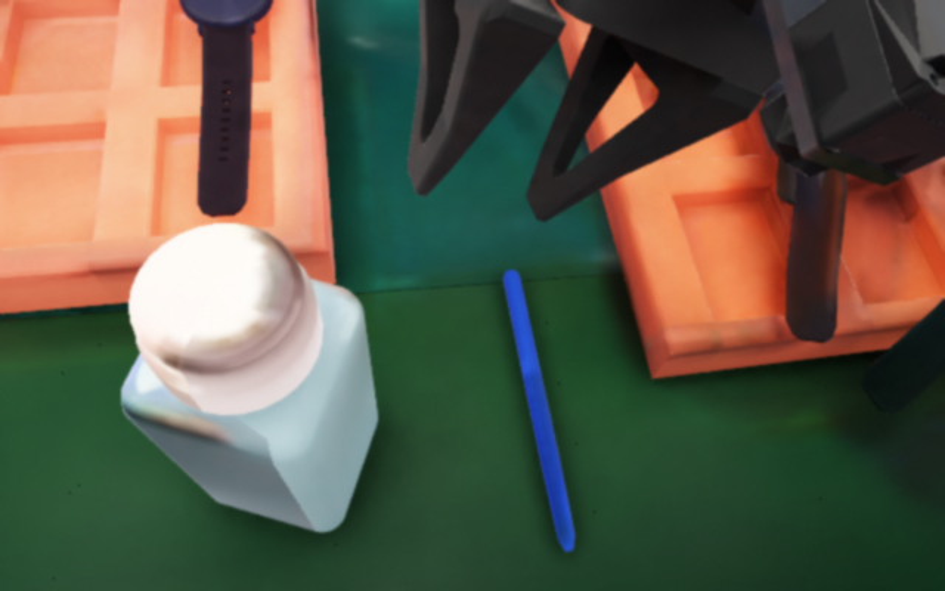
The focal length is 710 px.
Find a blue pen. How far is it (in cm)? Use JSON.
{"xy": [529, 373], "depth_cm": 30.1}
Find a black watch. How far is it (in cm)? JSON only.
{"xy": [225, 95], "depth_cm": 33.0}
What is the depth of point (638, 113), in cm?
34.9
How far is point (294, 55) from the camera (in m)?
0.35
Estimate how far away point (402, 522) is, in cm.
27.5
